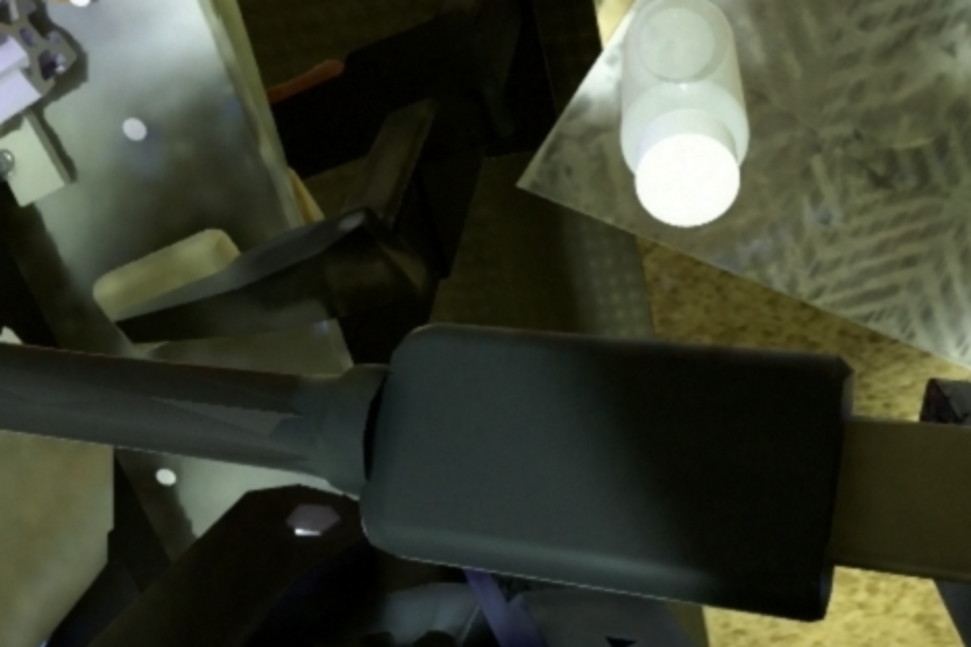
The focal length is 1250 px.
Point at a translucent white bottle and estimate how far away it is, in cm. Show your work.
Position in the image: (684, 50)
Endpoints: (621, 87), (739, 76)
Apparent size = √((739 - 621)² + (87 - 76)²) = 119 px
Real size ≈ 3.2 cm
Depth = focal length × real size / apparent size = 1250 × 3.2 / 119 = 33.6 cm
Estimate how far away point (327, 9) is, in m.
1.291
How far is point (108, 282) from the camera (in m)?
0.380
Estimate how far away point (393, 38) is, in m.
0.444
